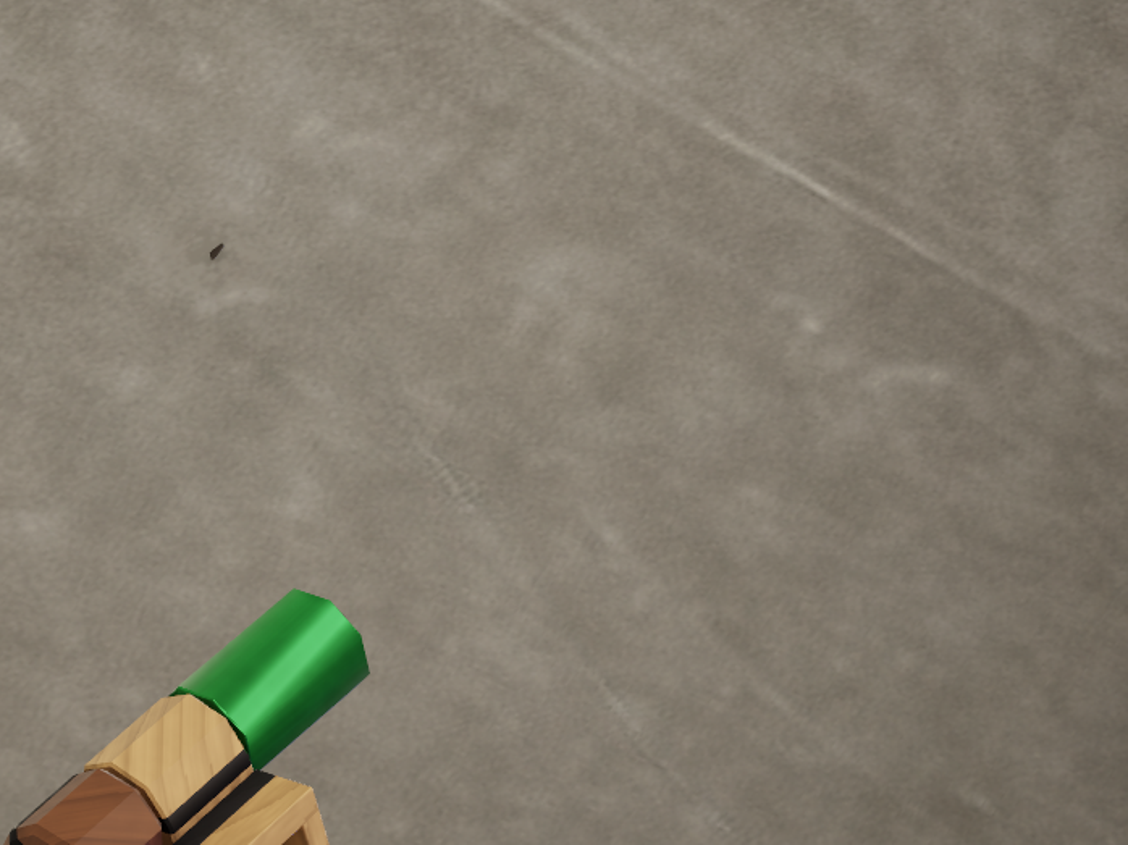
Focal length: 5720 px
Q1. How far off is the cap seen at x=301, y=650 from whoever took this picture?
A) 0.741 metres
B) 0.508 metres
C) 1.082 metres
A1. A

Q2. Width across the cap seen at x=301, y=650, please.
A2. 0.015 metres

